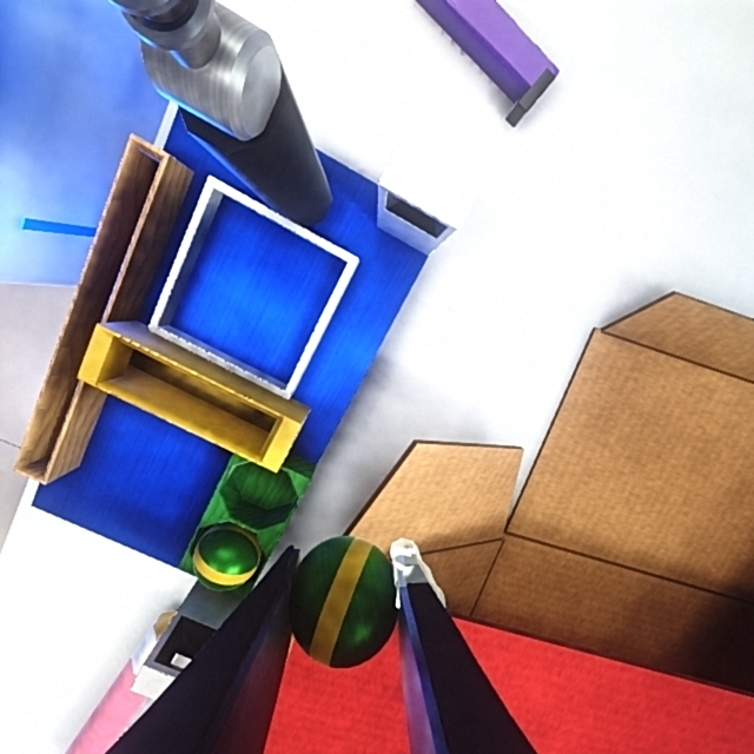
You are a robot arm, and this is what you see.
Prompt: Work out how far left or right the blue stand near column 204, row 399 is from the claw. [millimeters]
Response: left 70

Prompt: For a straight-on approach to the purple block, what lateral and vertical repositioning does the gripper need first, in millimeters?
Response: right 56, up 154

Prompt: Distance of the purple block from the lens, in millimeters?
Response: 139

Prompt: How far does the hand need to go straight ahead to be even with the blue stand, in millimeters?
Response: 69

